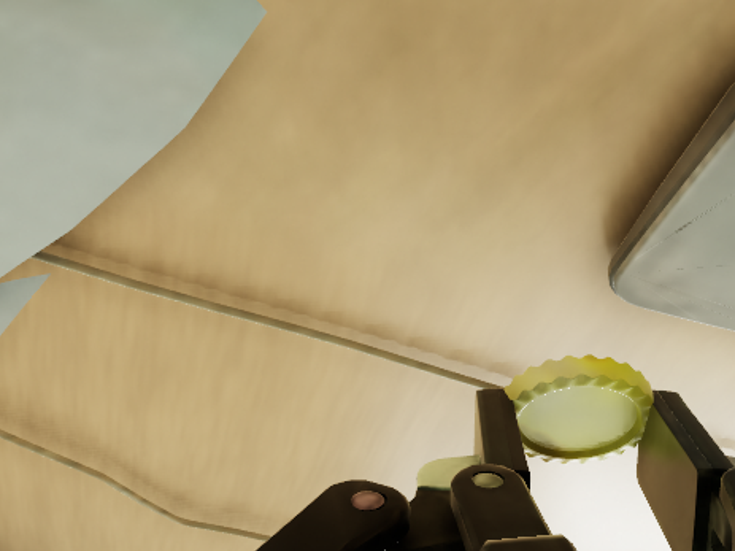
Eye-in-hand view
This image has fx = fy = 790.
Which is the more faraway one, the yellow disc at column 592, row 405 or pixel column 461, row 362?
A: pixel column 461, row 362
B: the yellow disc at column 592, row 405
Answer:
A
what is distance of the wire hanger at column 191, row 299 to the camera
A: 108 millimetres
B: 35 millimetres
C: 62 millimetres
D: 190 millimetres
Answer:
D
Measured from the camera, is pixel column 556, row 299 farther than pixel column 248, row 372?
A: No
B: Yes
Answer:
A
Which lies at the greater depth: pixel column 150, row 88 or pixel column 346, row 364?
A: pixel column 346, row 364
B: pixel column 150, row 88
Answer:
A
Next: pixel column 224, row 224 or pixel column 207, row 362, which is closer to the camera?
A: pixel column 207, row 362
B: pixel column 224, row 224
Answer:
B
